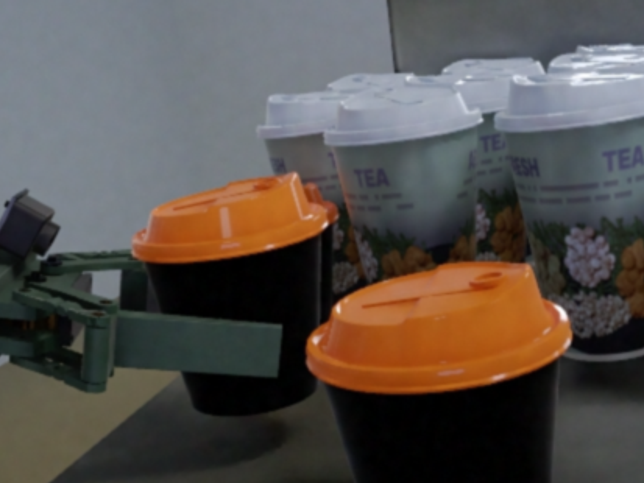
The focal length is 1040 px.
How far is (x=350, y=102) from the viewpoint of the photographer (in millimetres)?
623

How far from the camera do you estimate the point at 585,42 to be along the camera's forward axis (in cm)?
81.5

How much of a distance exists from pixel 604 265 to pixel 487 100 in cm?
15.3

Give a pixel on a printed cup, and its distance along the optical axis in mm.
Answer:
[569,226], 540 mm

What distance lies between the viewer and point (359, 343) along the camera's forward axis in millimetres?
346

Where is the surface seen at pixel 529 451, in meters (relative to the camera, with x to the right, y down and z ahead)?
(0.069, 0.070, 0.349)

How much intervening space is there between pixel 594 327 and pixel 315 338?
229mm

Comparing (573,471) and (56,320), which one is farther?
(56,320)

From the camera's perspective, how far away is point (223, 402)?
474 mm

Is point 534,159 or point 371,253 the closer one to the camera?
point 534,159

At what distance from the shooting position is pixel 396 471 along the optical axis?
1.142ft

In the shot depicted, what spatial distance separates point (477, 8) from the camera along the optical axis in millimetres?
833

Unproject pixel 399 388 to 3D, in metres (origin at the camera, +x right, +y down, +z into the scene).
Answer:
(0.025, 0.047, 0.331)

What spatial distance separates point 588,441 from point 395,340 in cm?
16.5

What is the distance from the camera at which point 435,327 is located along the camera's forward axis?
334mm

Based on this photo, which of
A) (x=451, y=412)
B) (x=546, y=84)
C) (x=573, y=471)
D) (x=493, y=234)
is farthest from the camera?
(x=493, y=234)

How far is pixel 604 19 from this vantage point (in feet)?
2.649

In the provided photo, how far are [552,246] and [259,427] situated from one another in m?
0.180
